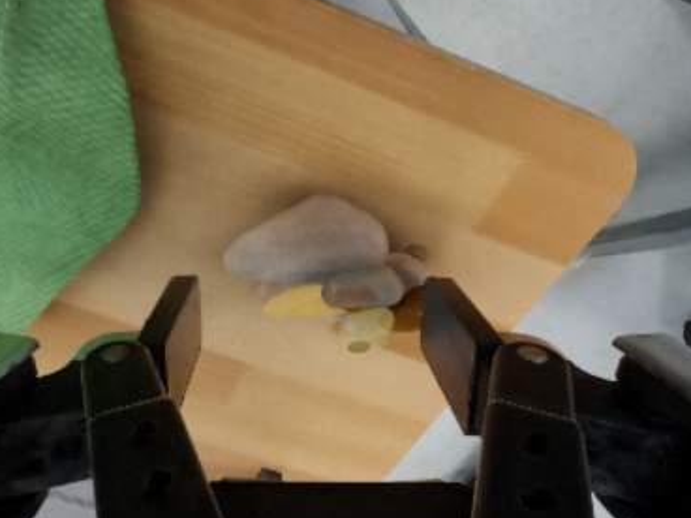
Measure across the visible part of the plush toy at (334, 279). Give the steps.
Real size ≈ 4.7 cm
Opposite edges: (270, 217), (389, 332)
Apparent size = √((389 - 270)² + (332 - 217)²) = 165 px
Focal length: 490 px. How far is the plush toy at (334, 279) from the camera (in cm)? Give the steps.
Distance from the camera = focal length × real size / apparent size = 490 × 4.7 / 165 = 14.0 cm
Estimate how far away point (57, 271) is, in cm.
15.8
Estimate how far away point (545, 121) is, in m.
0.14
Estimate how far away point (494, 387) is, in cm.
7.9
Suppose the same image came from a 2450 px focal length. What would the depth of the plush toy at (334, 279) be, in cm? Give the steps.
Distance from the camera = focal length × real size / apparent size = 2450 × 4.7 / 165 = 69.8 cm
